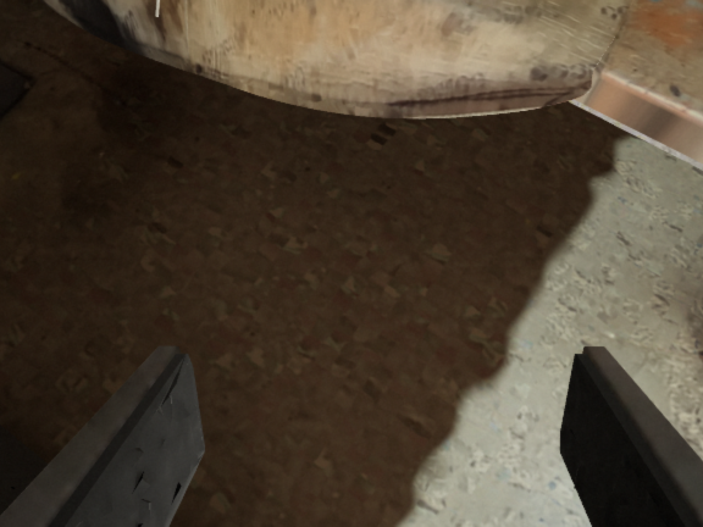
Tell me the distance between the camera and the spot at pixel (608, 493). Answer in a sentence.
The depth is 76 millimetres.
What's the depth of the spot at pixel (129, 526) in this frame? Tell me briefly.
Roughly 76 millimetres.
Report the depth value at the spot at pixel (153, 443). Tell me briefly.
84 millimetres from the camera.
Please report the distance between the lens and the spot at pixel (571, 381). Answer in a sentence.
That's 92 millimetres.
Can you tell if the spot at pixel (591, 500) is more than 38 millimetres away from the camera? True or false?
true
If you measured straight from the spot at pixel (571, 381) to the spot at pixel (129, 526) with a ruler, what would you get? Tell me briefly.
Somewhere around 78 millimetres.
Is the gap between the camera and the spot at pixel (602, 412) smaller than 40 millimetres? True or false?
false
